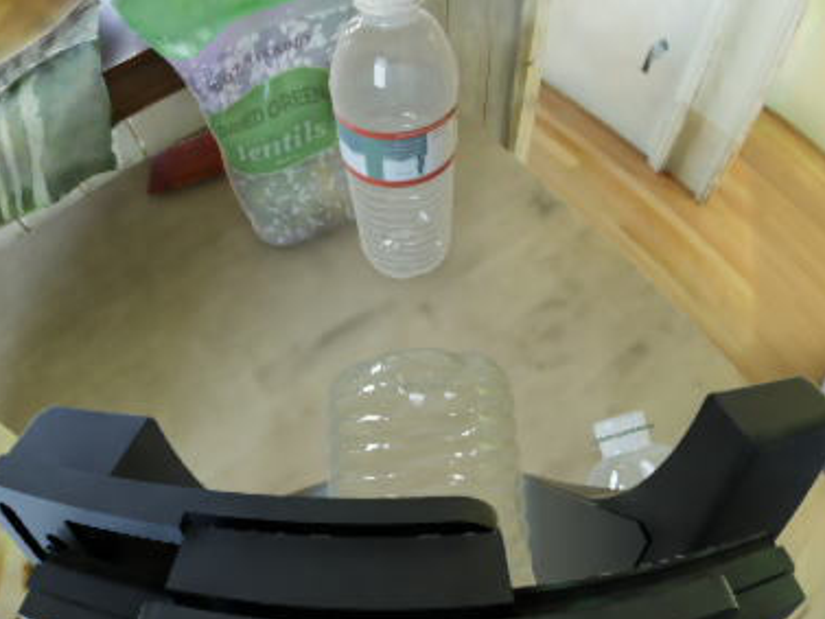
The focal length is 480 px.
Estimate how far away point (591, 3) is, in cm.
143.7
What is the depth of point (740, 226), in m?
1.43
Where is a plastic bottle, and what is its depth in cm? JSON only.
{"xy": [403, 75], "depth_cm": 19.0}
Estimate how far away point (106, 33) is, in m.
0.26
